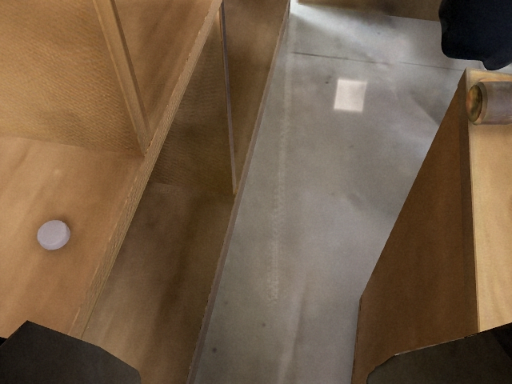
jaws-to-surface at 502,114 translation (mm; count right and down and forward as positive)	[+147, -31, +187]
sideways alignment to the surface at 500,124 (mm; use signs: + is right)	+151
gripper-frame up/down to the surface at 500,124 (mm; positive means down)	-23
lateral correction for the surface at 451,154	right
